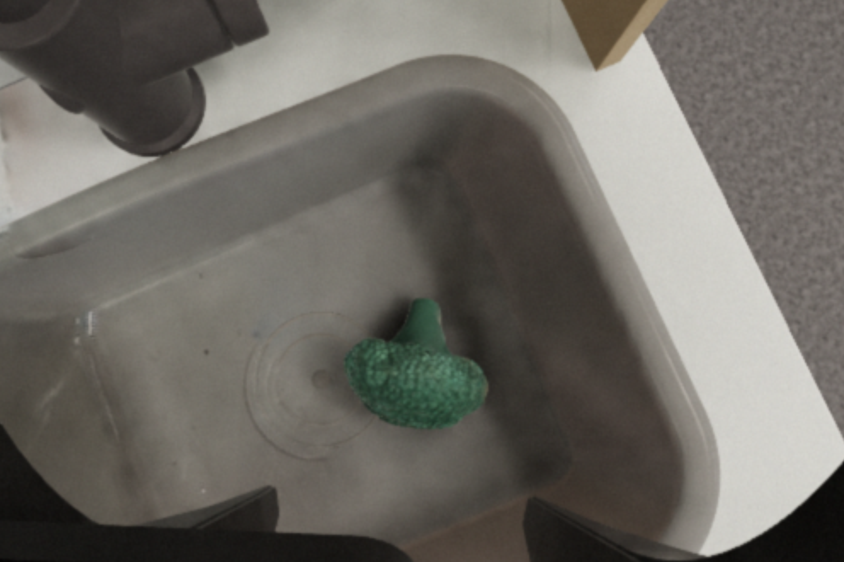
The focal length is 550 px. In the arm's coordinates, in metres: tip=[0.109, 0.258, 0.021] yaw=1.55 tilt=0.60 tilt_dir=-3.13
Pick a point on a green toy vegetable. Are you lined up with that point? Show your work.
Green toy vegetable: pixel (424, 389)
Spot straight below the gripper: (404, 446)
Error right in the picture ≈ 0.006 m
Error up in the picture ≈ 0.029 m
Picture right, in the arm's axes = (cos(yaw), sin(yaw)) = (cos(1.55), sin(1.55)) = (0.021, 1.000)
Picture up, in the arm's axes = (-sin(yaw), cos(yaw)) = (-1.000, 0.021)
Move = error right * picture right + error up * picture up = 0.006 * (0.021, 1.000) + 0.029 * (-1.000, 0.021) = (-0.029, 0.007) m
New position = tip + move = (0.109, 0.258) + (-0.029, 0.007) = (0.080, 0.265) m
Length of the move = sqrt((-0.029)^2 + 0.007^2) = 0.030 m
Lined up (within 0.02 m)? 0.030 >= 0.02, so no
